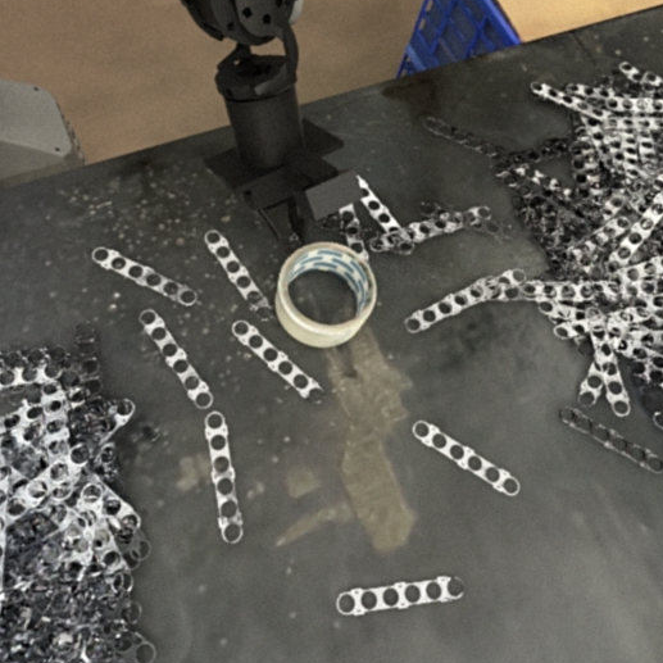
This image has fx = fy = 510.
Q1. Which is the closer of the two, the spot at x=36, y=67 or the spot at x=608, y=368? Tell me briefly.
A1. the spot at x=608, y=368

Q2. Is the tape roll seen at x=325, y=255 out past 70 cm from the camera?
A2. No

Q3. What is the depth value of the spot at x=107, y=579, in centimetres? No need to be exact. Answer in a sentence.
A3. Its depth is about 41 cm.

